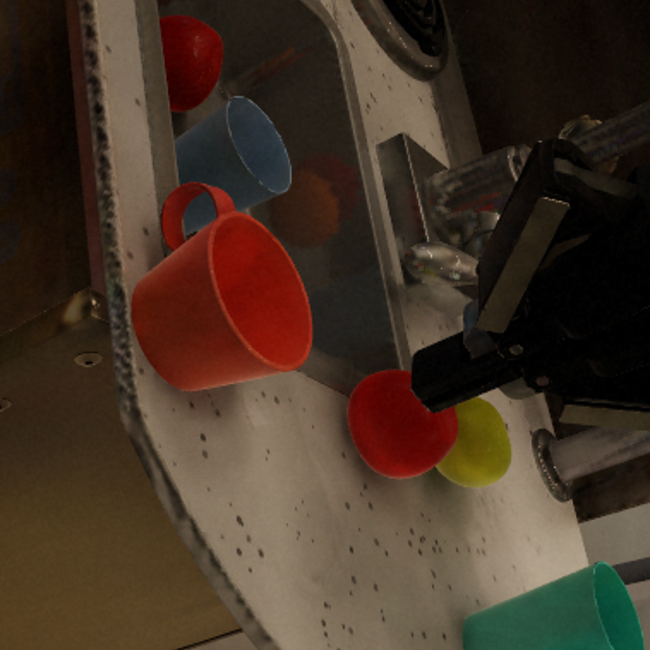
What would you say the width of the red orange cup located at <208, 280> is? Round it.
0.06 m
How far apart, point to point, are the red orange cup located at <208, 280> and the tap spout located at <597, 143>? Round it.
0.30 m
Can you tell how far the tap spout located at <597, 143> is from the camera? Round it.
0.62 m
